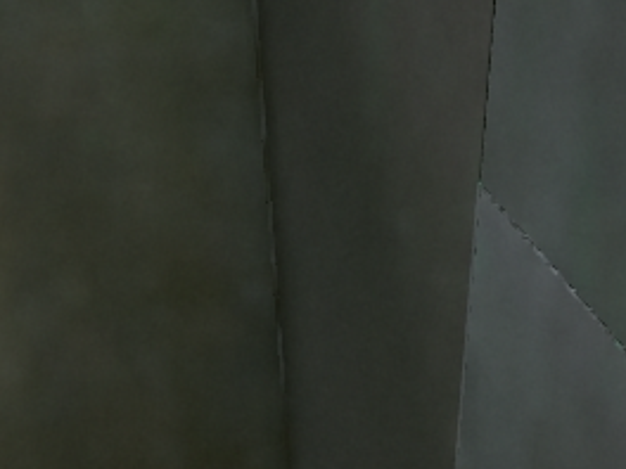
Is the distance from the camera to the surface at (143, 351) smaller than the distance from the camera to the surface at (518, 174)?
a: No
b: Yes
a
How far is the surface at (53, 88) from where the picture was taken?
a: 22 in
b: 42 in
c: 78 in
a
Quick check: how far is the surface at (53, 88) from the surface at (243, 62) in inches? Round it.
4 in
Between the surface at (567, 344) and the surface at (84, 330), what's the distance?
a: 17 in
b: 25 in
a
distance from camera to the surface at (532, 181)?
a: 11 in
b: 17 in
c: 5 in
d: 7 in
a
